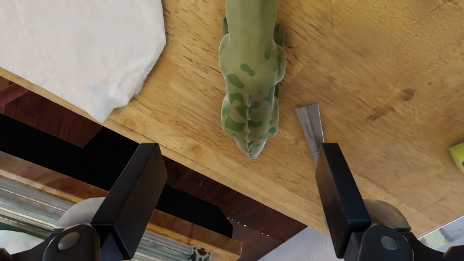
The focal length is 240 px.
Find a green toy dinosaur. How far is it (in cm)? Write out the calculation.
Location: (246, 75)
Edges: (219, 59), (285, 59)
Size in pixels = 285 - 219 = 66 px
Physical size ≈ 4.1 cm
Depth = focal length * physical size / size in pixels = 240 * 4.1 / 66 = 14.9 cm
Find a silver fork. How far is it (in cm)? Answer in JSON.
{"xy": [313, 120], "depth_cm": 22.0}
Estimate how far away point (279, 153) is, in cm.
24.6
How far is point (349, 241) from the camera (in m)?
0.073
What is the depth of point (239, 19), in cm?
13.2
